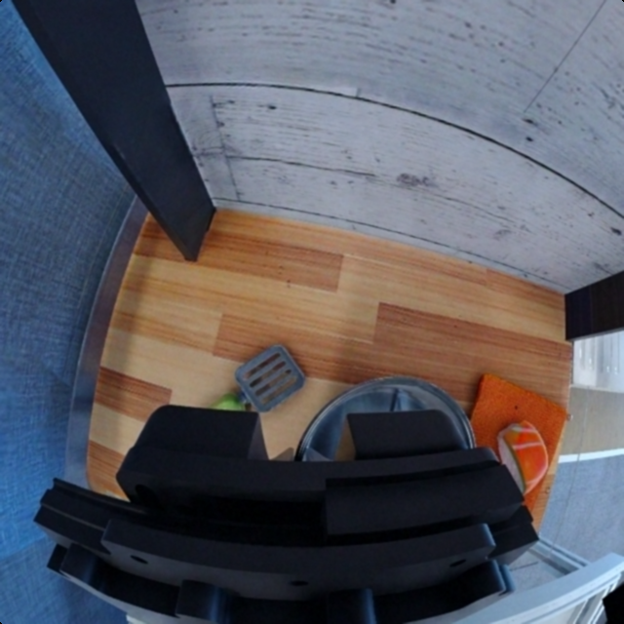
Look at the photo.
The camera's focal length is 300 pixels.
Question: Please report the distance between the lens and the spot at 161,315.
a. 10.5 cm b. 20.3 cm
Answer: b

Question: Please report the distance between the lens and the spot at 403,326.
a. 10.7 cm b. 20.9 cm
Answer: b

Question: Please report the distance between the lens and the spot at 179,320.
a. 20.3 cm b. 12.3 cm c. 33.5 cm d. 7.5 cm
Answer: a

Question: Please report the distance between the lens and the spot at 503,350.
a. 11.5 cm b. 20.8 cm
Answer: b

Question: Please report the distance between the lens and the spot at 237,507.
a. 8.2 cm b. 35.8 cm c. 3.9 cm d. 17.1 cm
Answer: c

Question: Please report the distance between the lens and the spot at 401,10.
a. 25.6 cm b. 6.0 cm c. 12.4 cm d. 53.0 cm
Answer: b

